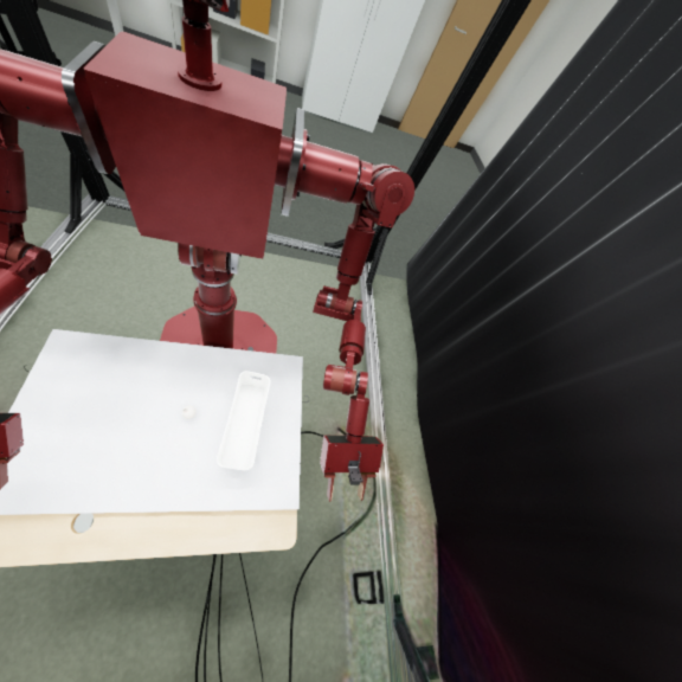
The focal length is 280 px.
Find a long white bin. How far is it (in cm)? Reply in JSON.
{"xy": [246, 430], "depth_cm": 88.0}
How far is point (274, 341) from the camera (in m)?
1.497
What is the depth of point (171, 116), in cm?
44.3
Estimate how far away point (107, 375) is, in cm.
84.9
